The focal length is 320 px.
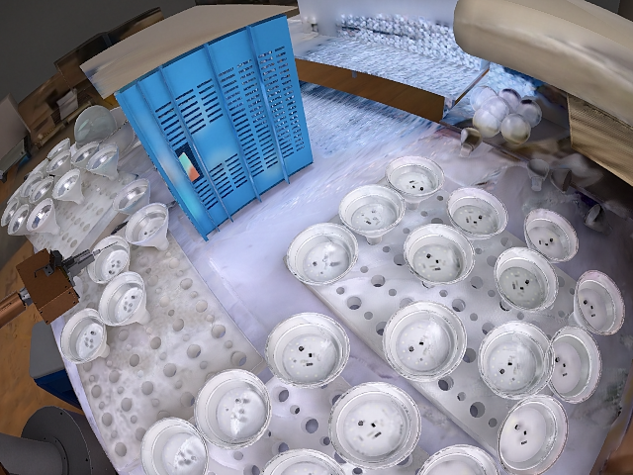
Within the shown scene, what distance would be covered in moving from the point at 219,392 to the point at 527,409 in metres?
0.452

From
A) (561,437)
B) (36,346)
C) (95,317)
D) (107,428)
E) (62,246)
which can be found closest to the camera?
(561,437)

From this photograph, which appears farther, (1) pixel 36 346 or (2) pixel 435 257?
(1) pixel 36 346

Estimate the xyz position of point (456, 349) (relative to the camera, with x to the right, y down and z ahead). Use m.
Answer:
(0.196, 0.157, 0.401)

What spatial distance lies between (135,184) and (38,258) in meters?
0.344

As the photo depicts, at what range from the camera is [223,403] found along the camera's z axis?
1.383 ft

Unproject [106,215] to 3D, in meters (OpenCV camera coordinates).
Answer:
(-0.595, -0.063, 0.771)

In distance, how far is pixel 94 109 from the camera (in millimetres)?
970

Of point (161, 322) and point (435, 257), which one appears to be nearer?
point (435, 257)

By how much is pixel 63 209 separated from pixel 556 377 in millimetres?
1328

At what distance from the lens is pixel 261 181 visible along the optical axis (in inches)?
30.03

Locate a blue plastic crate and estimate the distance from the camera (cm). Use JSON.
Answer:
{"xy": [195, 43], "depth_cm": 47.2}

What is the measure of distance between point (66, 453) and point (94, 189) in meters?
1.036

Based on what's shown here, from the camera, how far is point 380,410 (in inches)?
15.33

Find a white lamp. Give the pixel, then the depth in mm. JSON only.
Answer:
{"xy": [387, 434], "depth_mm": 365}

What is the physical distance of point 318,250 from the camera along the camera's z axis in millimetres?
561

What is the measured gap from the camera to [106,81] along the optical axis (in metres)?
0.468

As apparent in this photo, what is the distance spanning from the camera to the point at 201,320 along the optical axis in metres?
0.573

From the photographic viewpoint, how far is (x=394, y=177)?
2.076 feet
